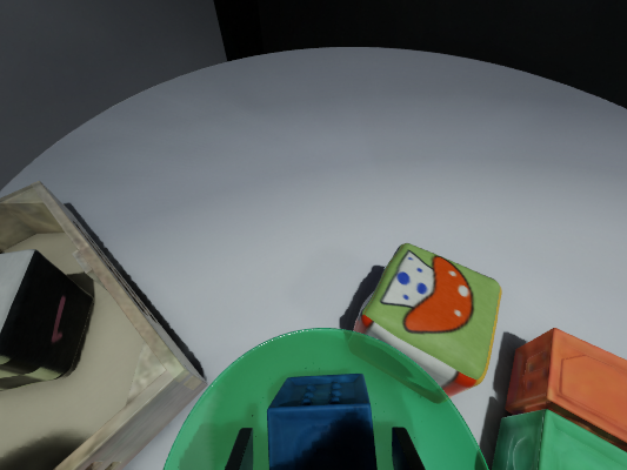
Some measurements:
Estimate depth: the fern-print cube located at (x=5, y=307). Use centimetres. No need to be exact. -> 18 centimetres.
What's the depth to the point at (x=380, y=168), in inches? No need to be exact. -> 16 inches.
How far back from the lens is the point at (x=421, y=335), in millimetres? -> 174 millimetres.
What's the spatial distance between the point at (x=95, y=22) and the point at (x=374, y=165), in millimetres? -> 652 millimetres.
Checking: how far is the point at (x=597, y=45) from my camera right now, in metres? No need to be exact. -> 0.62 metres.
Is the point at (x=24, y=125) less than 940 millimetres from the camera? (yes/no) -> Yes.
